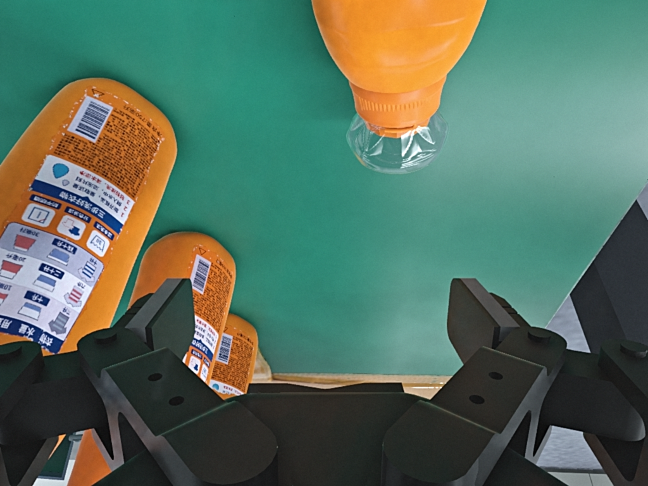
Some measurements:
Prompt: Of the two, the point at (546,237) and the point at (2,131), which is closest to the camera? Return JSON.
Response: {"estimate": "point at (2,131)"}

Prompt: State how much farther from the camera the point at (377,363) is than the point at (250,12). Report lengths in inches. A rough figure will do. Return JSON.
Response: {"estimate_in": 14}

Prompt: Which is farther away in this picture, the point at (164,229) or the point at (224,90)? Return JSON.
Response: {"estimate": "point at (164,229)"}

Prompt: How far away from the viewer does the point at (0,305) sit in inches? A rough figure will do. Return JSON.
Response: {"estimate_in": 8}

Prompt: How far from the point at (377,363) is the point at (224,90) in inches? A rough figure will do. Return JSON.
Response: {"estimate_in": 17}

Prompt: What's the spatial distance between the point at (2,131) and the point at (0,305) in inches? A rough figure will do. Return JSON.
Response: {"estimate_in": 8}

